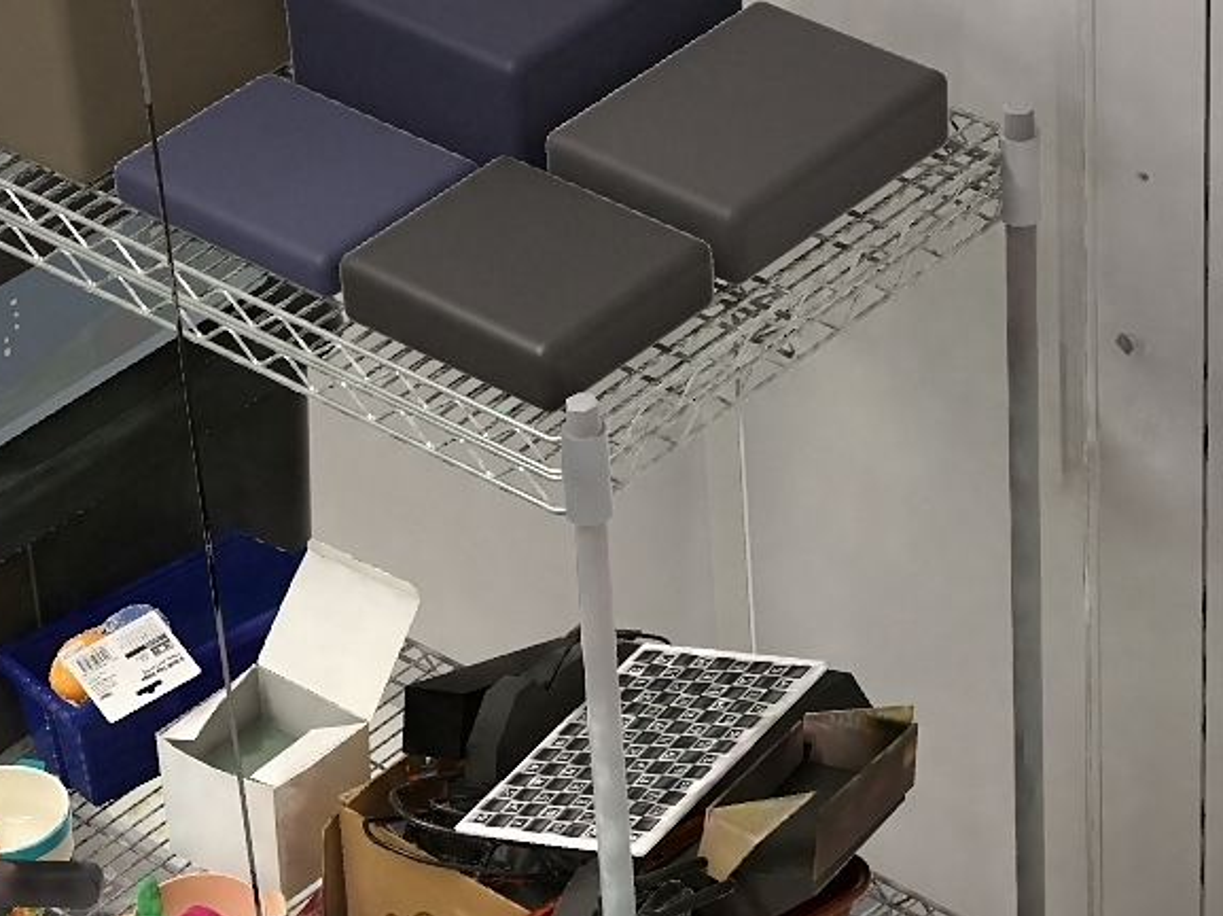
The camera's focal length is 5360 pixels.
Input: What distance separates the dark grey case seen at <533, 304> from the camera?
Output: 395 cm
Input: What distance separates the grey case seen at <766, 83> from the camera?
Output: 416 cm
Input: need width of the dark grey case seen at <533, 304>
Output: 23 cm
